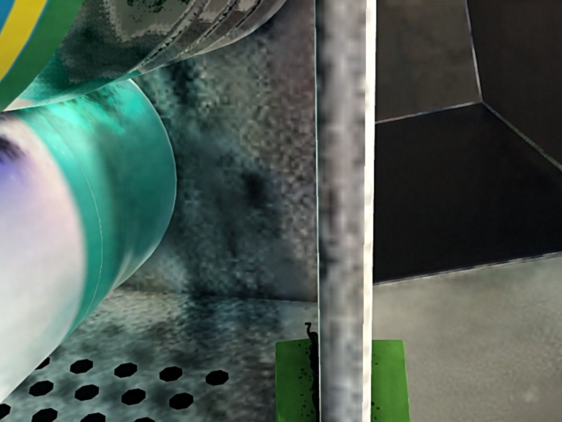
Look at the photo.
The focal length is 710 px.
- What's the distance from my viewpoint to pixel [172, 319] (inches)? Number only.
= 8.6
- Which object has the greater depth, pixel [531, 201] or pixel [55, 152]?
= pixel [531, 201]
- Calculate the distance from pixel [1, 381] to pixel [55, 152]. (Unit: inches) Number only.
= 1.9
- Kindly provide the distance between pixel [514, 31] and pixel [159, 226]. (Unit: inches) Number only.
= 10.7
